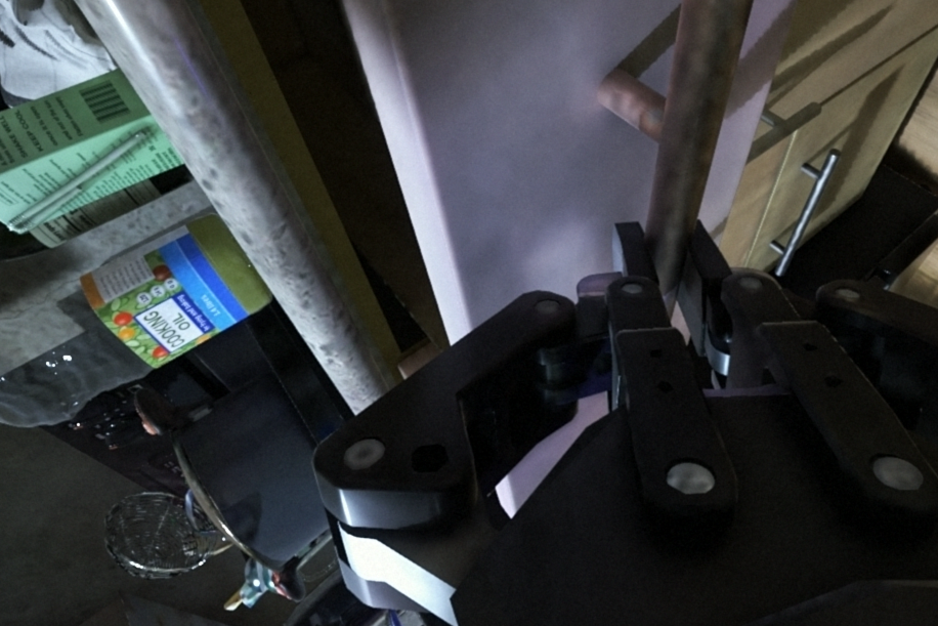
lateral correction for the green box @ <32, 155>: left
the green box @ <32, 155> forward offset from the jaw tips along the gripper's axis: 19.1 cm
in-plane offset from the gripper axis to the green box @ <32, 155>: left by 32.9 cm, down by 2.4 cm
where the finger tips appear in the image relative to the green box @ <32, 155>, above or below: below
